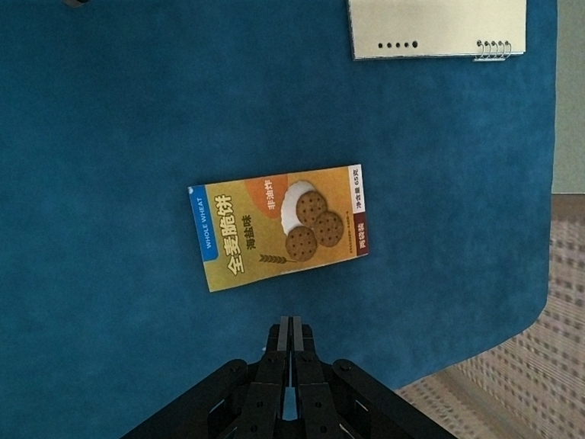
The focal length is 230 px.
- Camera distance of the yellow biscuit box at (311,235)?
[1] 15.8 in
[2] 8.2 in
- [2]
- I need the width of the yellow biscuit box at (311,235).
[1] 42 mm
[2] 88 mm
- [2]
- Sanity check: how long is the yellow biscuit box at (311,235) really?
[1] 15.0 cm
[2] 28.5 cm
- [1]
